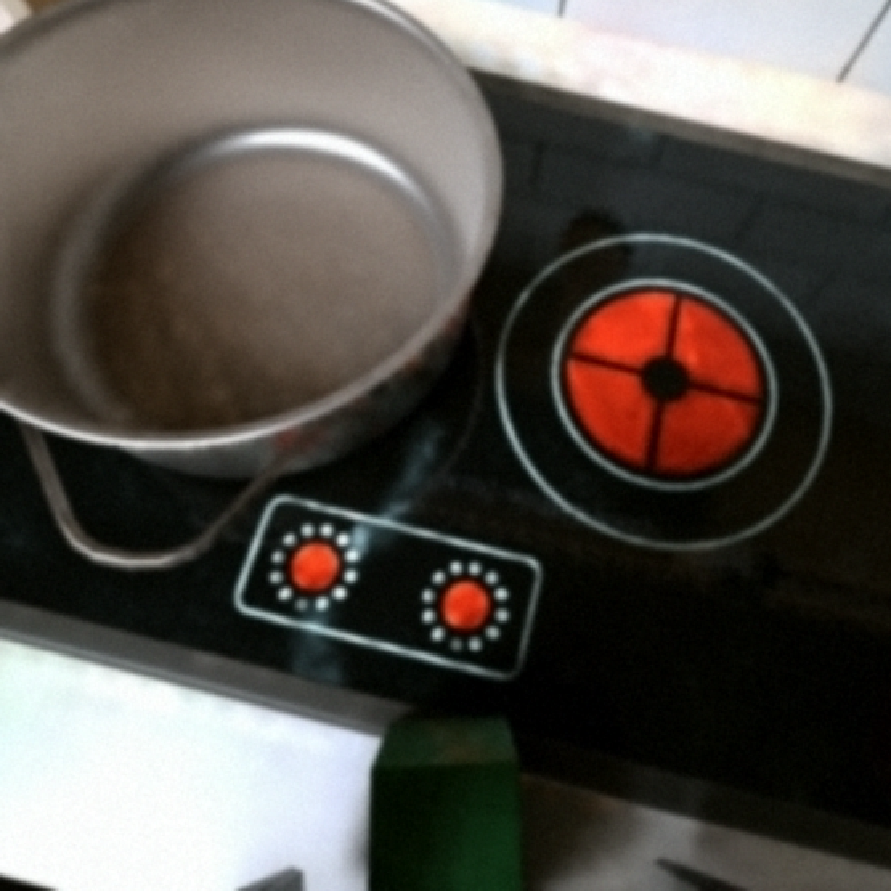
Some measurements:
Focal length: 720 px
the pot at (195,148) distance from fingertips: 20 cm.
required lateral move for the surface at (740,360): Right.
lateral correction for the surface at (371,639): Left.
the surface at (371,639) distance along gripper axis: 4 cm.
